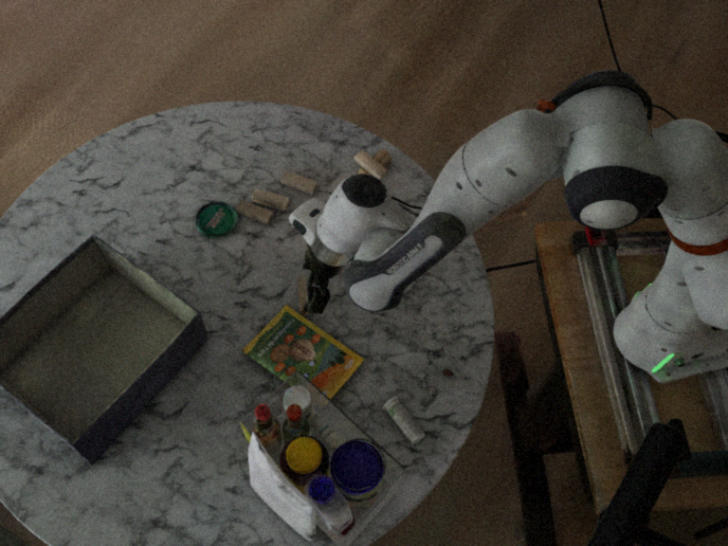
The blue-lidded container at (357, 473) and the dark storage box at (92, 340): which is further from the camera? The dark storage box.
Out of the spot at (57, 217) and the spot at (493, 181), which is closer in? The spot at (493, 181).
Range to the spot at (210, 503)? No need to be exact. 4 feet.
Depth to the spot at (584, 343), please. No need to be exact. 5 feet.
